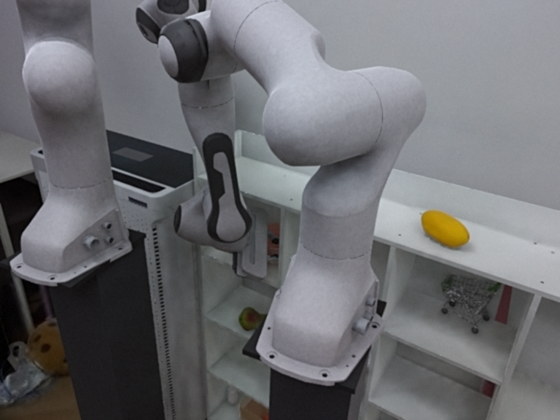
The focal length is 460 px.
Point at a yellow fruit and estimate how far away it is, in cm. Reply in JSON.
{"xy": [439, 220], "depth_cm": 95.2}
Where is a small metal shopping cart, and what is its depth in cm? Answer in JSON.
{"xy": [444, 288], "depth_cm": 110.8}
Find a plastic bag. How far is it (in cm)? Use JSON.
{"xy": [12, 382], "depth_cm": 183.6}
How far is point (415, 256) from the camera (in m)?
1.175
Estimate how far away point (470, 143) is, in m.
1.061
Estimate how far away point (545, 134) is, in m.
0.970
